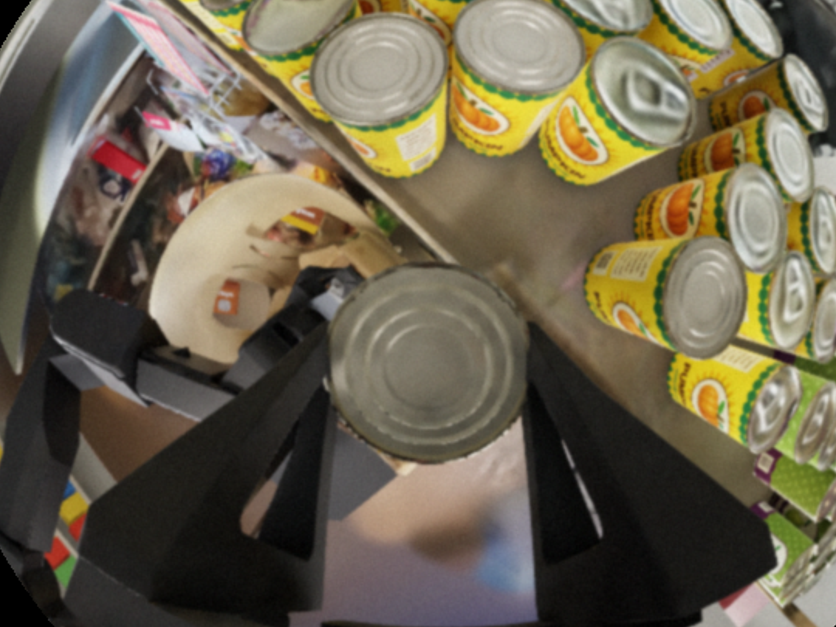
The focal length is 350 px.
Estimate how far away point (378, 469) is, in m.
1.054
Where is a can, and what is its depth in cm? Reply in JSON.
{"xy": [457, 342], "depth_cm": 8.8}
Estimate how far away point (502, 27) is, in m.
0.112
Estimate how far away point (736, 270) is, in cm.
12.2
